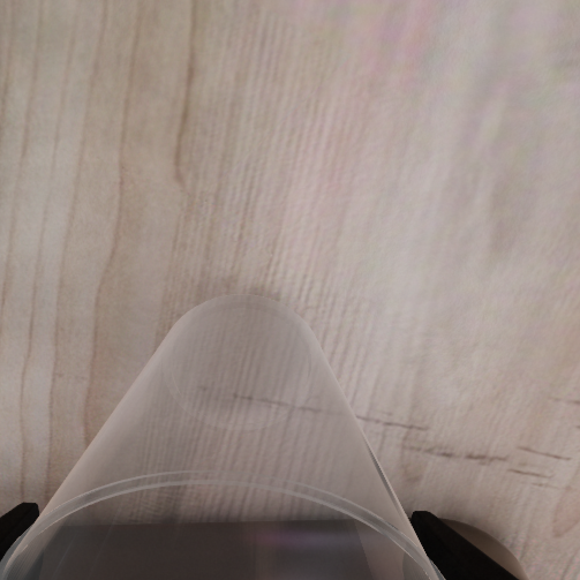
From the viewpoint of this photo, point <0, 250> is 16cm away.
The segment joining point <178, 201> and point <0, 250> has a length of 5cm.
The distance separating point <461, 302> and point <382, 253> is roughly 3cm.
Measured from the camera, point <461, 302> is 18cm away.
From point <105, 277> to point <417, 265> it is 9cm.
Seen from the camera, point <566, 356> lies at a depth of 19cm.
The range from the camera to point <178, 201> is 16cm.
